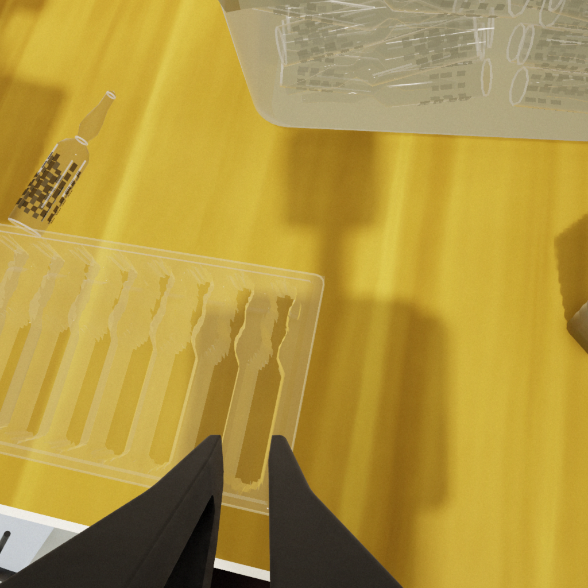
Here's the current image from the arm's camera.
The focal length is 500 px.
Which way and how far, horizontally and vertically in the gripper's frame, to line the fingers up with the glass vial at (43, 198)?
Left by 10.5 centimetres, up by 3.9 centimetres.

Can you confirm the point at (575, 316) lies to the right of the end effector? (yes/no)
Yes.

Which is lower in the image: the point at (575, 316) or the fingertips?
The fingertips.

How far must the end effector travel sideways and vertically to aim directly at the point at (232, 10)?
Left by 1.0 centimetres, up by 11.1 centimetres.

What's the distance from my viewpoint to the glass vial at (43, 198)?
23.4 centimetres.

